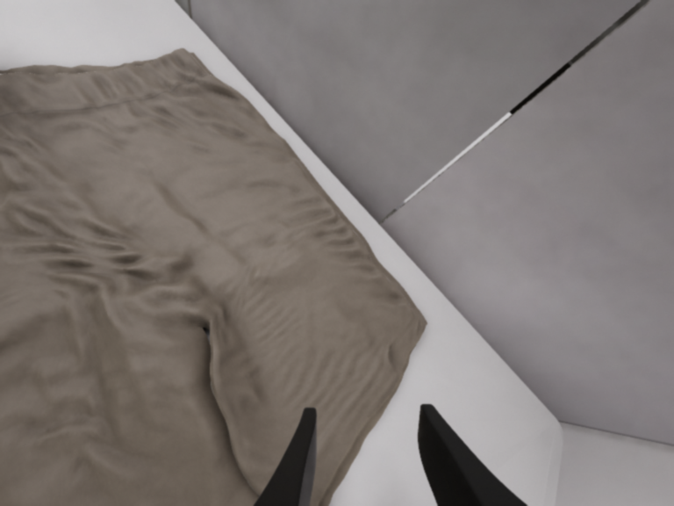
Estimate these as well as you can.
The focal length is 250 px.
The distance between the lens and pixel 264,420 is 9 inches.
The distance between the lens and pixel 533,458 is 13 inches.
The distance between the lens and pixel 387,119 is 11 inches.
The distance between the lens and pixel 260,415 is 9 inches.
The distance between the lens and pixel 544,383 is 13 inches.
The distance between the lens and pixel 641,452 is 11 inches.
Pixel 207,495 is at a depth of 8 inches.
